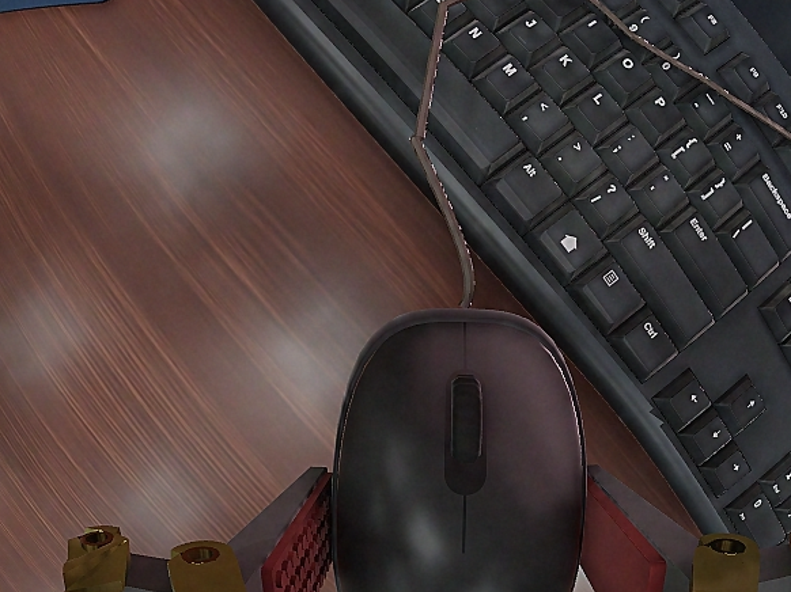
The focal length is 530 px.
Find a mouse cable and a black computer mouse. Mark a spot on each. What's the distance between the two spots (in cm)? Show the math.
Mouse cable: pixel (451, 220), depth ≈ 12.2 cm
Black computer mouse: pixel (503, 424), depth ≈ 10.7 cm
Offset in the image plane ≈ 4.7 cm
Depth offset = 12.2 − 10.7 = 1.5 cm
Straight-line distance = √(offset in the image plane² + depth offset²) = √(4.7² + 1.5²) = 4.9 cm
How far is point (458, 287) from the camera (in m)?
0.200
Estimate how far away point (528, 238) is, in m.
0.182
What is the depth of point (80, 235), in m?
0.197
